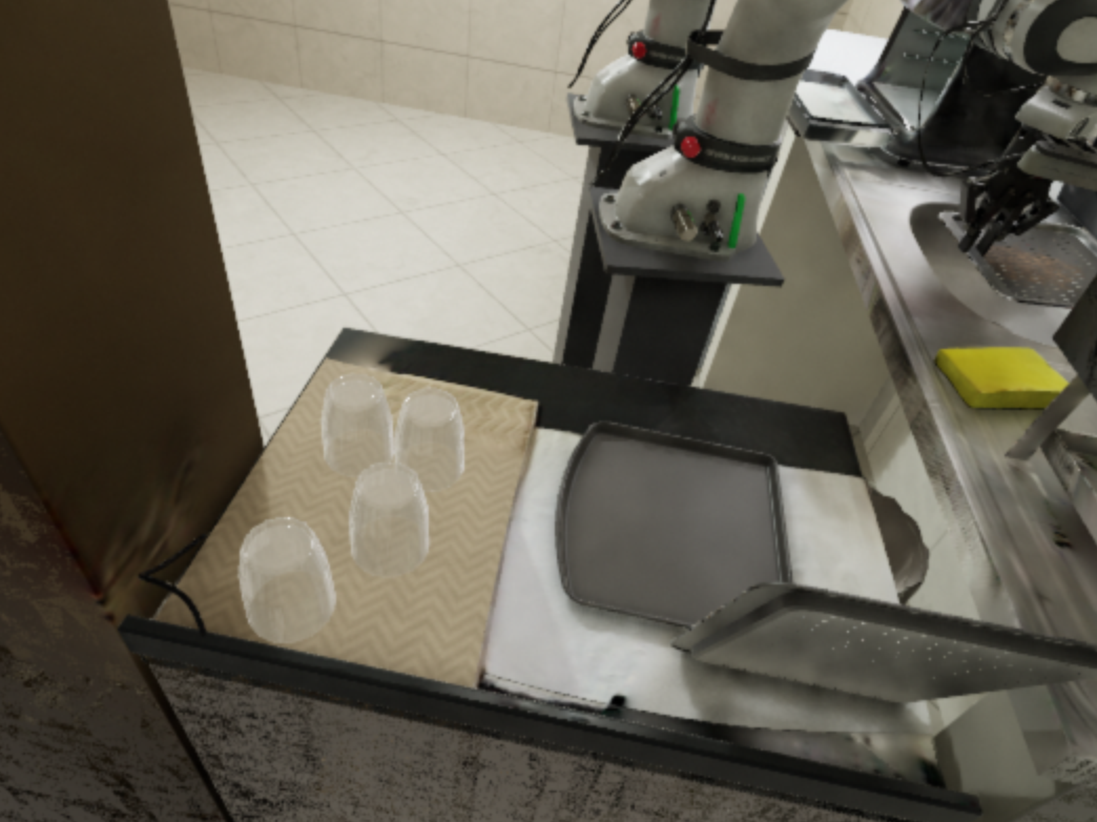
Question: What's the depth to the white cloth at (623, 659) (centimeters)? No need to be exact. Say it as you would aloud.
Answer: Sixty-two centimetres.

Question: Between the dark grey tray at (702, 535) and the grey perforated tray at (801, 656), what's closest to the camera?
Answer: The grey perforated tray.

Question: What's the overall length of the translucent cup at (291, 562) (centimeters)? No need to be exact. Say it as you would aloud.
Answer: Eleven centimetres.

